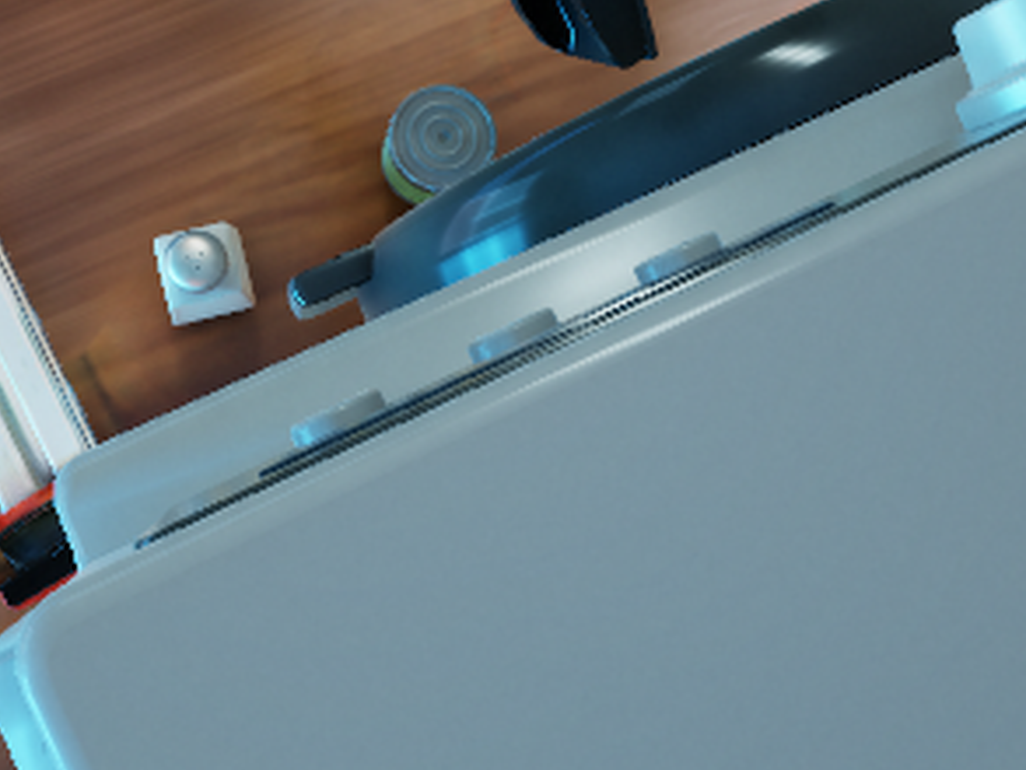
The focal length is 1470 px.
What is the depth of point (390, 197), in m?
0.665
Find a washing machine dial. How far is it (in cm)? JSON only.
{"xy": [1010, 33], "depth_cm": 24.7}
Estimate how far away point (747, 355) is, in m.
0.184
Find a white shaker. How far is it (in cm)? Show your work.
Position in the image: (201, 292)
Opposite edges: (164, 282), (244, 262)
Apparent span = √((244 − 164)² + (282 − 262)²) = 82 px
True span ≈ 3.2 cm
Depth = focal length × true span ÷ apparent span = 1470 × 3.2 ÷ 82 = 57.4 cm
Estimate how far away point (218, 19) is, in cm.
65.8
